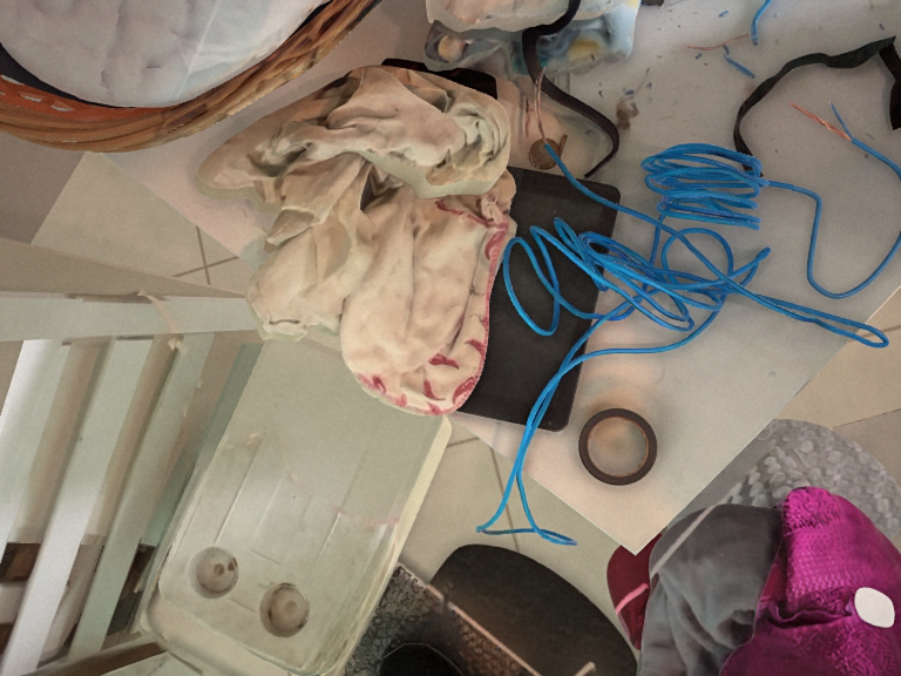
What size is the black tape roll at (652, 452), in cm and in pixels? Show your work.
Real size: about 5.4 cm
Edge pixels: (578, 447), (656, 447)
Apparent size = 656 - 578 = 78 px
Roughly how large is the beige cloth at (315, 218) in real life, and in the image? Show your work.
Real size: about 25.1 cm
Edge pixels: (197, 189), (500, 263)
Apparent size = sqrt((500 - 197)^2 + (263 - 189)^2) = 312 px
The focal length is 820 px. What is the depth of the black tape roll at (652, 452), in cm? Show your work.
Distance = focal length * real size / apparent size = 820 * 5.4 / 78 = 56.8 cm
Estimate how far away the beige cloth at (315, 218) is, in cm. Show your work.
Distance = focal length * real size / apparent size = 820 * 25.1 / 312 = 66.0 cm
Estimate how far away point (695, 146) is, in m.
0.534
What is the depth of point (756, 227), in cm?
55.2
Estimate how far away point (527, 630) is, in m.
1.375
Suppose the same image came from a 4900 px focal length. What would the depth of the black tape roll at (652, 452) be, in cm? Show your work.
Distance = focal length * real size / apparent size = 4900 * 5.4 / 78 = 339.2 cm
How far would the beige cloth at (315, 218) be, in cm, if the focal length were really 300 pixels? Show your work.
Distance = focal length * real size / apparent size = 300 * 25.1 / 312 = 24.1 cm
